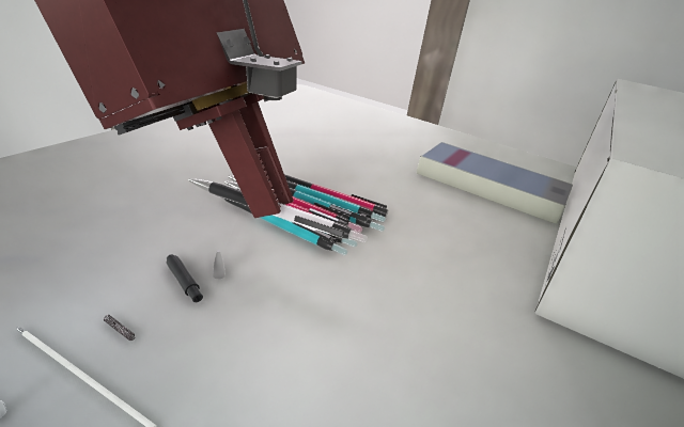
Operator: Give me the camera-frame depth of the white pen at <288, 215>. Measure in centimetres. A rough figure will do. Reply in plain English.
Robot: Somewhere near 30cm.
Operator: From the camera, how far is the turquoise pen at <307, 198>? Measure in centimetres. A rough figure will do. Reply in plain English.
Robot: Its depth is about 39cm.
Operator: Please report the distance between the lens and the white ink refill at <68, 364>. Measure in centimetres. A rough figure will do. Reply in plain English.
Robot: 22cm or so.
